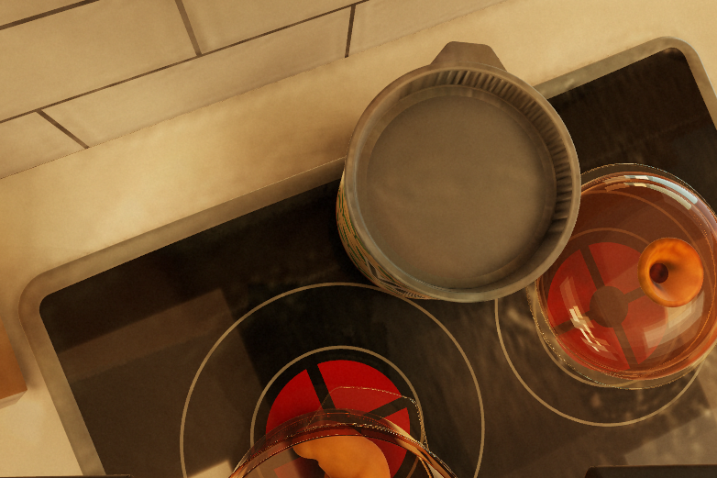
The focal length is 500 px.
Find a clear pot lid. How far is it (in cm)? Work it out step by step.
Pixel: (621, 275)
Opposite edges: (590, 378), (686, 183)
Size in pixels = √((686 − 590)² + (378 − 183)²) = 217 px
Actual size ≈ 8.3 cm
Depth = focal length × actual size ÷ size in pixels = 500 × 8.3 ÷ 217 = 19.1 cm
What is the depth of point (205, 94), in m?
0.176
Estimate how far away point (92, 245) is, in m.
0.177
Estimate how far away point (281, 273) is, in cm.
18.1
